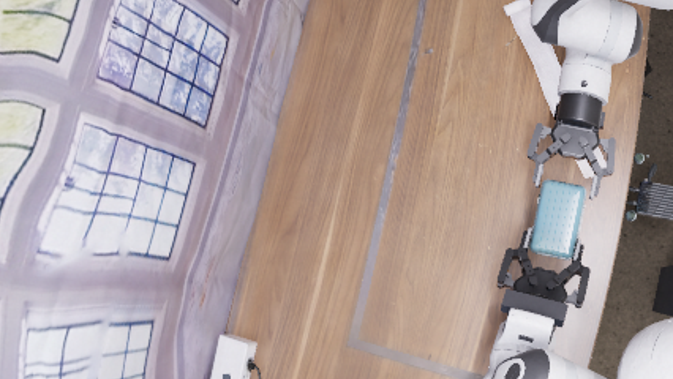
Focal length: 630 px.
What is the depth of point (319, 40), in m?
1.36
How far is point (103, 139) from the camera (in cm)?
86.4
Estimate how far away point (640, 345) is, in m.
0.51
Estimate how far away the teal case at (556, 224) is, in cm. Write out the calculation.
Actual size ≈ 11.9 cm
Edge pixels: (551, 257), (565, 181)
Size in the image = sqrt((565 - 551)^2 + (257 - 181)^2) = 77 px
Distance from the camera = focal length * actual size / size in the image = 630 * 11.9 / 77 = 97.4 cm
